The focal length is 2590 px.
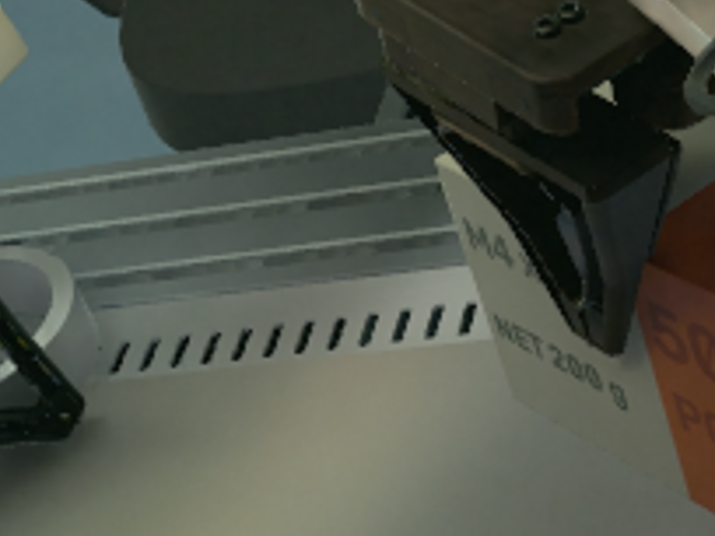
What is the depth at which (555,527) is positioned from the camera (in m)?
0.72

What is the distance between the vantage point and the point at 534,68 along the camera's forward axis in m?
0.48

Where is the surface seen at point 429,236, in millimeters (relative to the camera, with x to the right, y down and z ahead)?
(24, -10, 860)

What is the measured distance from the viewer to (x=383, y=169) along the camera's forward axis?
0.89 meters

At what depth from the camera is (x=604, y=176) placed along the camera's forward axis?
1.614 ft

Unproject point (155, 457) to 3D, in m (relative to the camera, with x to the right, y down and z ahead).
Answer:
(-0.063, 0.059, 0.802)

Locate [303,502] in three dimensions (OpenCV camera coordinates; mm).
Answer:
(-16, 69, 761)

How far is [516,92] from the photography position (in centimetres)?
48.2

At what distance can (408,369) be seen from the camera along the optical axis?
0.80 meters

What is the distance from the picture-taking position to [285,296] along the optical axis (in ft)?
2.80

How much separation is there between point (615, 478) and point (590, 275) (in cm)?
19.8

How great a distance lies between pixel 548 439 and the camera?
2.460ft

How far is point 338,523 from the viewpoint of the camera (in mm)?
749
